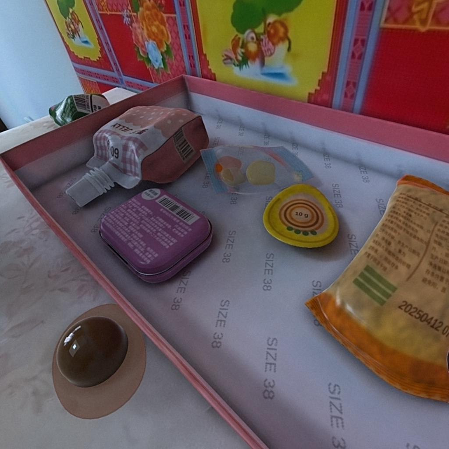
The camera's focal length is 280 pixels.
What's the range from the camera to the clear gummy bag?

174 mm

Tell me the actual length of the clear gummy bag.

67 mm

